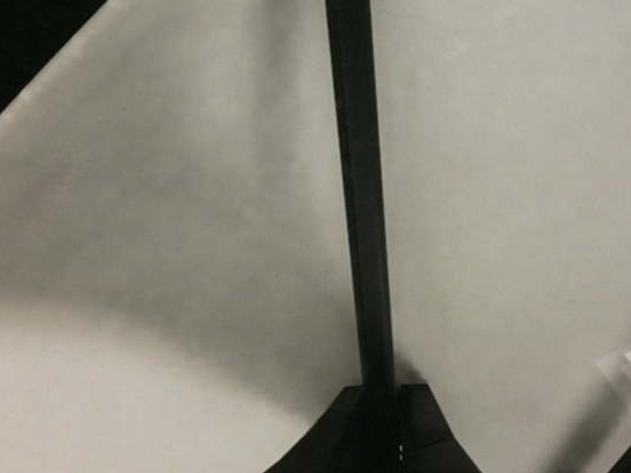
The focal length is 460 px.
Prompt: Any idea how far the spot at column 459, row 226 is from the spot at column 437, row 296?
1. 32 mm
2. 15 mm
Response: 2.

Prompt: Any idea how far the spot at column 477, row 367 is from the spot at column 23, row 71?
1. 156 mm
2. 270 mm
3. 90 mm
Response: 3.

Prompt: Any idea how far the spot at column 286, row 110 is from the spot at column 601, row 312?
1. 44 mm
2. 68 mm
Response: 2.

